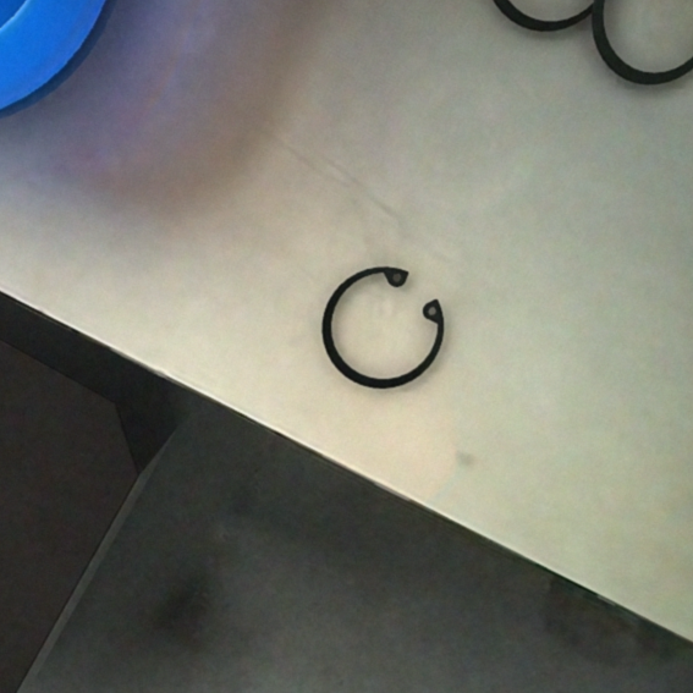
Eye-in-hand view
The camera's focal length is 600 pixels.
the spot at pixel column 110, row 568 depth from viewpoint:
94 centimetres
the spot at pixel column 344, row 647 farther than the spot at pixel column 286, row 402 by:
80 centimetres
depth reading for the spot at pixel column 462, row 193:
18 centimetres
the spot at pixel column 375, row 26 z distance from camera:
17 centimetres
